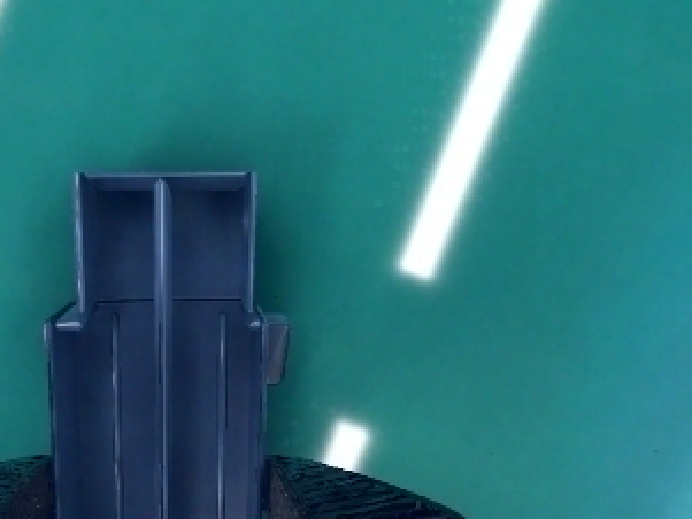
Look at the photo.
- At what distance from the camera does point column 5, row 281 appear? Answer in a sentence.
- From the viewpoint of this photo, point column 5, row 281 is 7 in away.
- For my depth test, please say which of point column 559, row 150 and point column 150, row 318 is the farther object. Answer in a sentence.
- Of point column 559, row 150 and point column 150, row 318, the camera is farther from point column 559, row 150.
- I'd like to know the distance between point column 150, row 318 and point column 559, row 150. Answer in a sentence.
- The Euclidean distance from point column 150, row 318 to point column 559, row 150 measures 5 in.
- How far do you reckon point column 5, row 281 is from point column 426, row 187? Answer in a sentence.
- The Euclidean distance from point column 5, row 281 to point column 426, row 187 measures 4 in.
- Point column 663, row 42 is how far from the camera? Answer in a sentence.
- The z-distance from the camera to point column 663, row 42 is 8 in.
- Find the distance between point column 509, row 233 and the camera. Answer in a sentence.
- The estimated depth of point column 509, row 233 from the camera is 8 in.
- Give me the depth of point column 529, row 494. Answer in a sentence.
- In camera coordinates, point column 529, row 494 has a depth of 8 in.
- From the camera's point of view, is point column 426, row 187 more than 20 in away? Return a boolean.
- false
